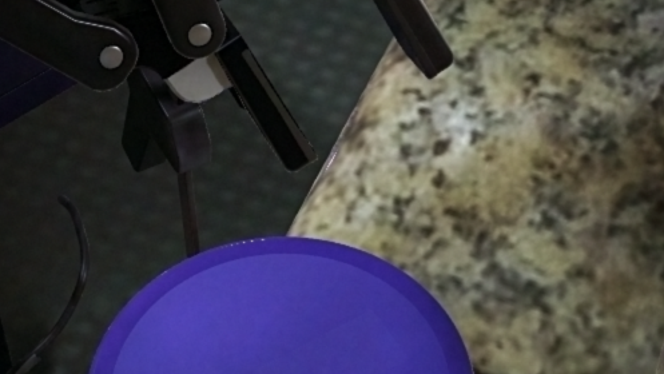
Is the surface at x=302, y=155 out past 90 cm from the camera? Return a boolean.

False

Please tell me the depth of the surface at x=489, y=318 as seen from the camera.

60.0 cm

Tell me how far into the scene the surface at x=299, y=342 sits, measured from the camera.

56.9 cm

